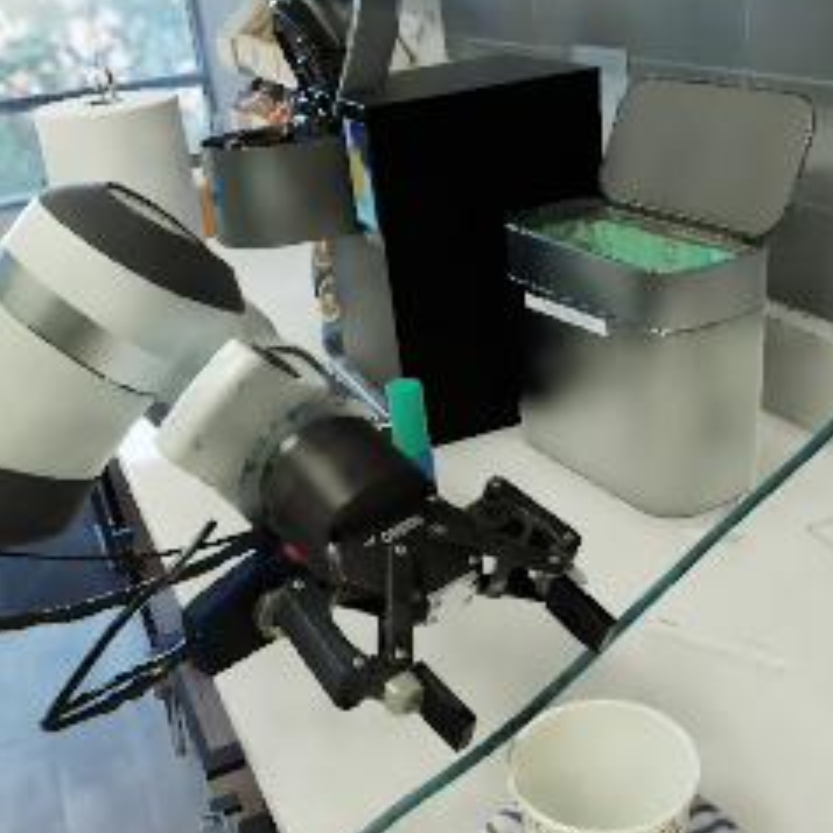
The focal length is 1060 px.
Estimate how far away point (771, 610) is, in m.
0.76
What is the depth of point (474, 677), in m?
0.72
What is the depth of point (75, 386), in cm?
47.9
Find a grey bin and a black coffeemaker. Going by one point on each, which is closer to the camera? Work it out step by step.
Grey bin: pixel (642, 295), depth ≈ 80.2 cm
Black coffeemaker: pixel (435, 316), depth ≈ 98.5 cm
Comparison: 80.2 < 98.5
Closer: grey bin
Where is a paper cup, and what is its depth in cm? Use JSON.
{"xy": [593, 757], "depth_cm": 52.8}
